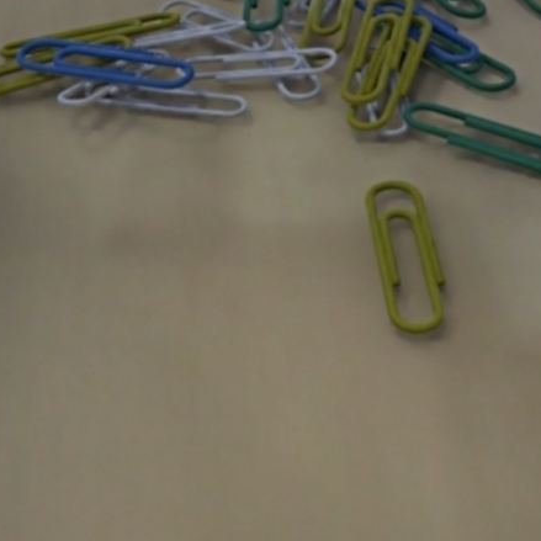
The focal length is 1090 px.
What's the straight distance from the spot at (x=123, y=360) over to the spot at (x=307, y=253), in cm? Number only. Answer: 3.2
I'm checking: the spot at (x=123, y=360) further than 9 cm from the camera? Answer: yes
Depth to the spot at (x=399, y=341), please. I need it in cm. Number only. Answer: 14.3
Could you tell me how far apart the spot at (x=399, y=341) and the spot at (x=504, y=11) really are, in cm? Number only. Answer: 9.4
